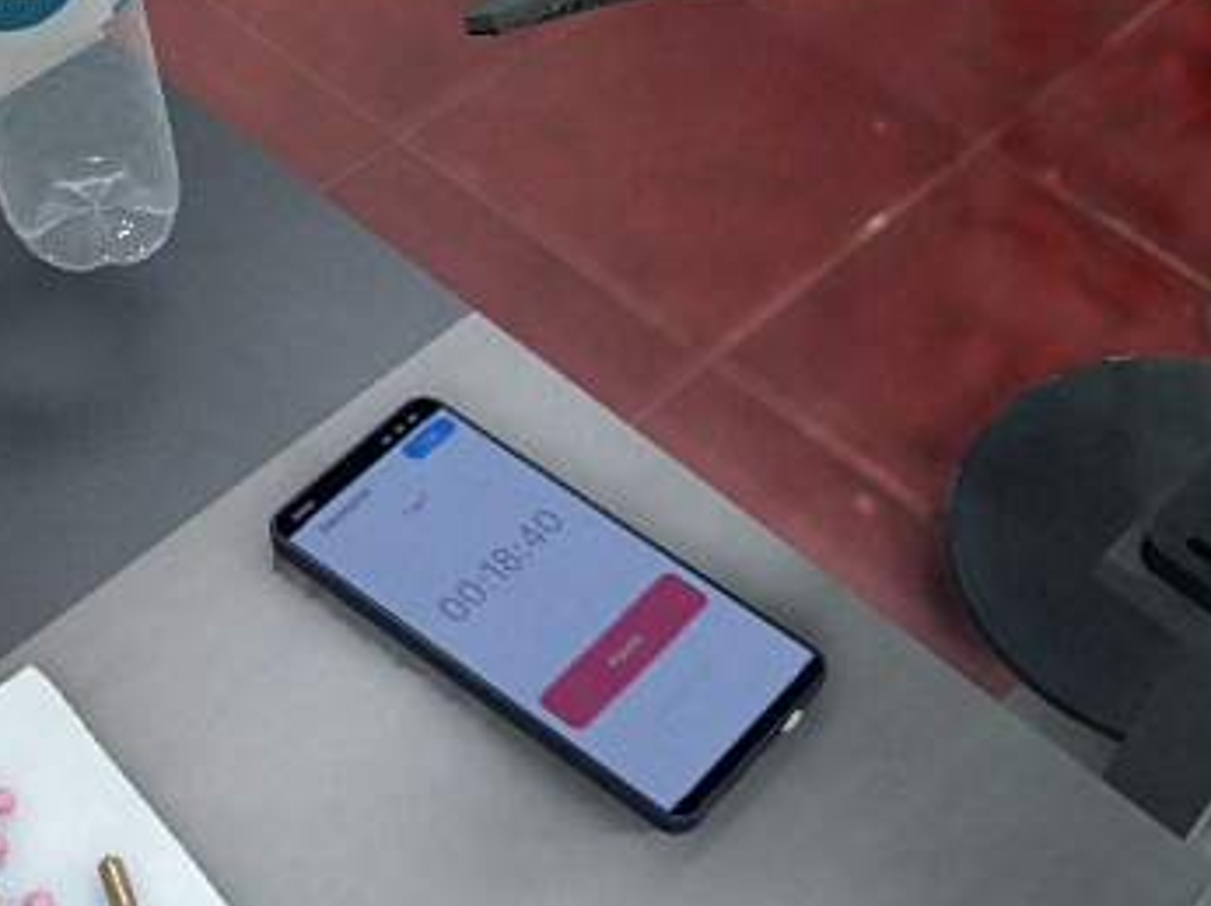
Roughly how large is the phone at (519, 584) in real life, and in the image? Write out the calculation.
True size ≈ 16.6 cm
Opposite edges: (339, 455), (762, 757)
Size in the image = √((762 − 339)² + (757 − 455)²) = 520 px
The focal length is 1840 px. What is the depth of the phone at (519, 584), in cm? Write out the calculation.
Depth = focal length × true size / size in the image = 1840 × 16.6 / 520 = 58.7 cm
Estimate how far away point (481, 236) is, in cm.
170.8
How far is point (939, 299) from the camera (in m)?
1.679
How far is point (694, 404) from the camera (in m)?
1.605
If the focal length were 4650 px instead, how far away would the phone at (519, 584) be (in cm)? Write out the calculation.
Depth = focal length × true size / size in the image = 4650 × 16.6 / 520 = 148.4 cm
